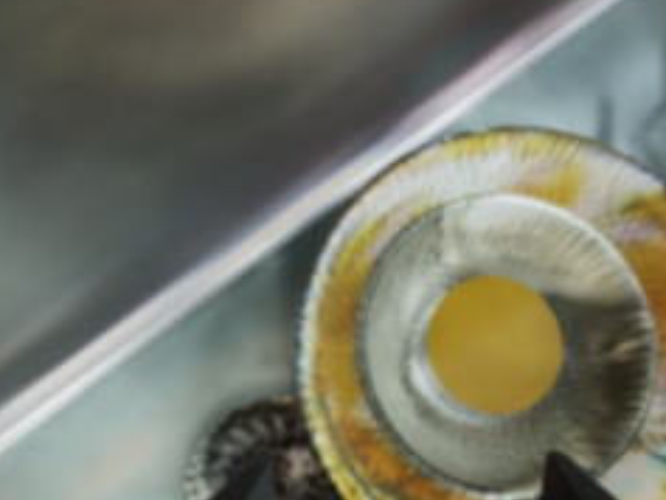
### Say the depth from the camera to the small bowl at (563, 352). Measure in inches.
around 10.2 inches

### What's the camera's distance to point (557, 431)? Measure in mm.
around 242 millimeters

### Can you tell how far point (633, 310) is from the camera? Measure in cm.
around 22.7 centimeters

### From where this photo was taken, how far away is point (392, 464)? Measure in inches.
around 9.6 inches

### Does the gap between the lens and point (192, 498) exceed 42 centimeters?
no

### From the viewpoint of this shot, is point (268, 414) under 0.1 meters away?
no

